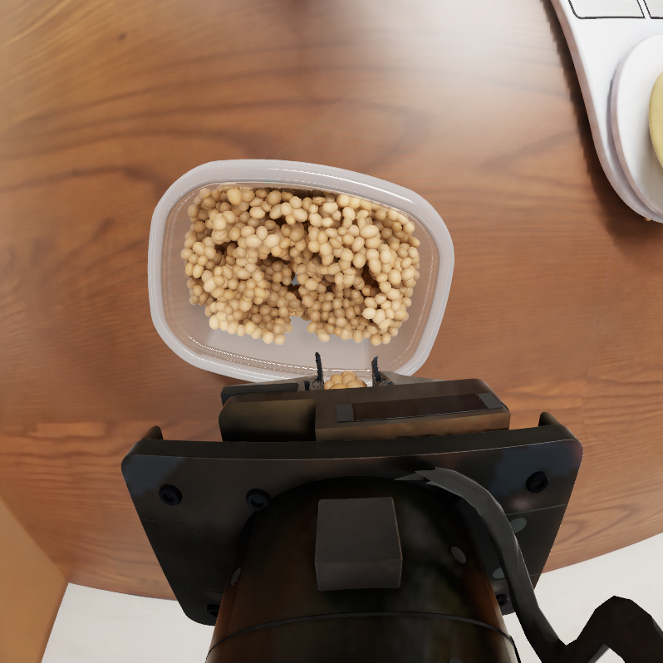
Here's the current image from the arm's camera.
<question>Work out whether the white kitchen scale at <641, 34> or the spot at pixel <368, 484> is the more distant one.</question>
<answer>the white kitchen scale at <641, 34></answer>
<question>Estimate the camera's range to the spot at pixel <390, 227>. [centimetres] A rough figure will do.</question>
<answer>approx. 22cm</answer>
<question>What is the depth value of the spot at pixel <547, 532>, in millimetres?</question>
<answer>approx. 82mm</answer>
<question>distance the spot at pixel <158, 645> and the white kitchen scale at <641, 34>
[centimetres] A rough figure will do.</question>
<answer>approx. 84cm</answer>
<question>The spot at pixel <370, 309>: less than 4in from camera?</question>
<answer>no</answer>
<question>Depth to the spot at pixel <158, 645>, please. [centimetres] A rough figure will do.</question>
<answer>approx. 42cm</answer>
